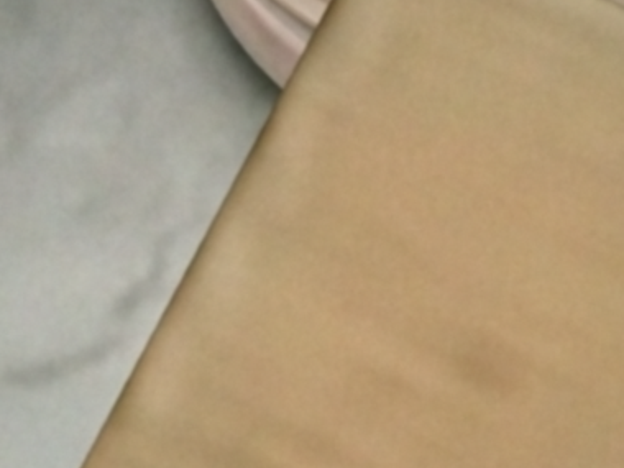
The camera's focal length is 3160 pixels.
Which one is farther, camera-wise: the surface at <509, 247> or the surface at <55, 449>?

The surface at <55, 449>

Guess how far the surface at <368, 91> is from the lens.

12.8in

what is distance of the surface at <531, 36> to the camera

12.8in

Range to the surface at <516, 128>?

12.7in

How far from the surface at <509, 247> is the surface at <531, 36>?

0.9in

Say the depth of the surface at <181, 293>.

12.7in

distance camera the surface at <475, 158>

12.7in

